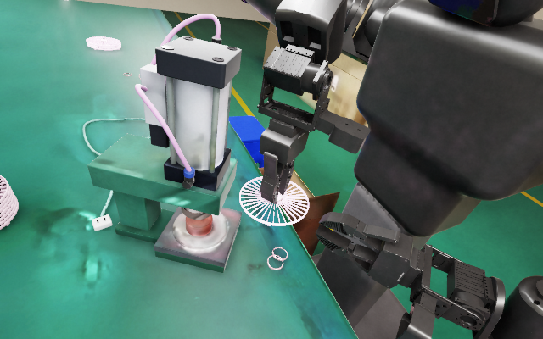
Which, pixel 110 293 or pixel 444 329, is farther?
pixel 444 329

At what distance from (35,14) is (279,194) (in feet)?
6.143

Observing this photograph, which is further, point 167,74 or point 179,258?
point 179,258

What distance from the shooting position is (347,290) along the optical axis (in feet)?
2.414

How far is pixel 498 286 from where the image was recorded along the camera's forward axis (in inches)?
15.29

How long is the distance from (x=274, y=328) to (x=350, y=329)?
0.419 feet

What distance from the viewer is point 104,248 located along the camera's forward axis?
47.4 centimetres

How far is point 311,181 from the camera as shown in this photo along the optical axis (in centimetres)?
197.8

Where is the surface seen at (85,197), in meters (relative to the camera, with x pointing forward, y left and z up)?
(0.554, 0.385, -0.059)

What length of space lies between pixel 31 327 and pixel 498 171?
665mm

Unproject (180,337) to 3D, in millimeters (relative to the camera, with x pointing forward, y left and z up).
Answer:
(387, 132, -243)

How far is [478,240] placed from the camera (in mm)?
1796

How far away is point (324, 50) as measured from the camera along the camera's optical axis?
368mm

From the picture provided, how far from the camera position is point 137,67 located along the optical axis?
45.55 inches

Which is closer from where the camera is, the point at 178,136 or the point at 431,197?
the point at 178,136

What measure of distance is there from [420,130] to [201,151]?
13.96 inches

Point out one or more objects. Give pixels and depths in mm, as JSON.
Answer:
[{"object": "white power socket", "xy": [100, 225], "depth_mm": 496}, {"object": "press machine", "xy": [193, 104], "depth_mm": 316}, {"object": "pink fan grille", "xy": [282, 197], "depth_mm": 541}]

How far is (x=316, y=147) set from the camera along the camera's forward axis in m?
2.381
